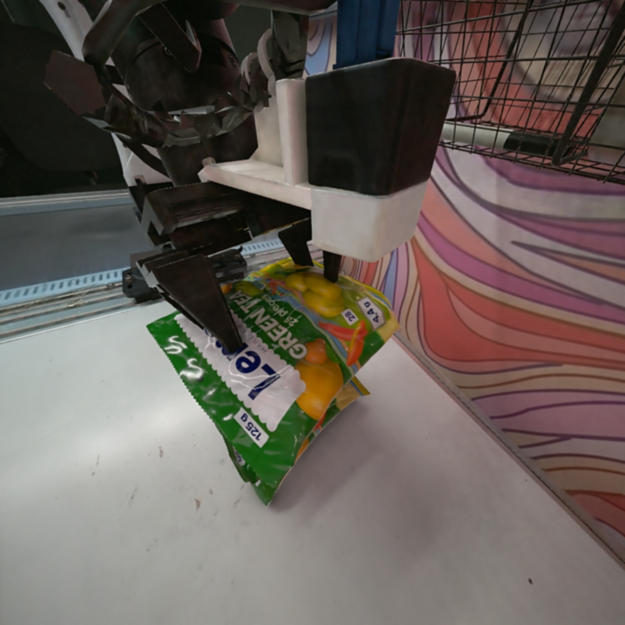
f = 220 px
- Can you tell how far the yellow-green snack bag at <331, 332> is from the camera?
A) 86 millimetres B) 53 millimetres C) 141 millimetres D) 32 millimetres
- C)
- Let me know the depth of the black wire basket at <614, 38>.
A) 18 millimetres B) 37 millimetres C) 74 millimetres
- C)
- Point <192, 181> — depth?
A) 59 millimetres B) 110 millimetres
- B)
